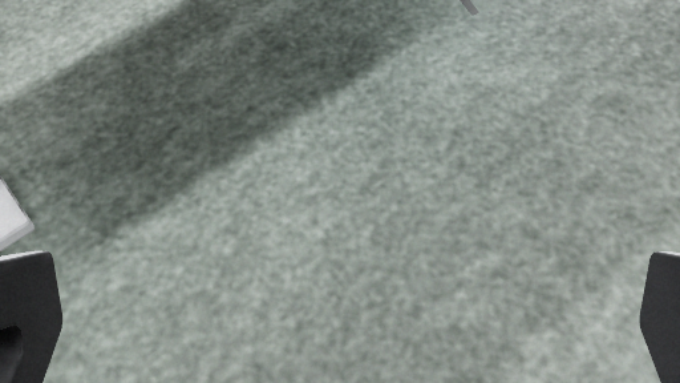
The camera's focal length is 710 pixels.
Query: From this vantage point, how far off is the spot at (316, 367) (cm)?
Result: 84.0
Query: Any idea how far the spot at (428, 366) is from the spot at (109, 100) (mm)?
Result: 620
